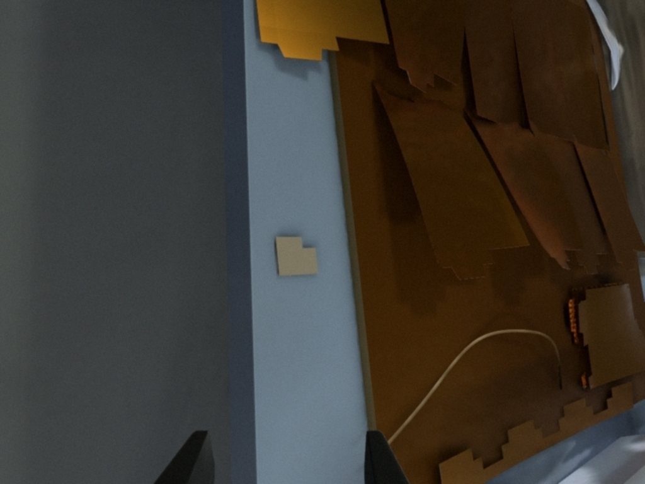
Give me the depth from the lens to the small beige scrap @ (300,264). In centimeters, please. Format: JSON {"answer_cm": 29.0}
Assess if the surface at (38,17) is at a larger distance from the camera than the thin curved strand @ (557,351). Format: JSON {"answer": true}
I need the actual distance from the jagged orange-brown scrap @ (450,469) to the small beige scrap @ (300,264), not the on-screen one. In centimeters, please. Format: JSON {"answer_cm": 15.5}
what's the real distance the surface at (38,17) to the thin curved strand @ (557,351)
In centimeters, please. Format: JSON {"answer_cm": 97.3}
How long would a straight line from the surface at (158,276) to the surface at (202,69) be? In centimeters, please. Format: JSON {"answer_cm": 44.9}
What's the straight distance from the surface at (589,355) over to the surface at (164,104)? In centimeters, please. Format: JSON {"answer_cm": 89.4}
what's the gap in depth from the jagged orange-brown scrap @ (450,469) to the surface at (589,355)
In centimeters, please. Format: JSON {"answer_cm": 13.8}
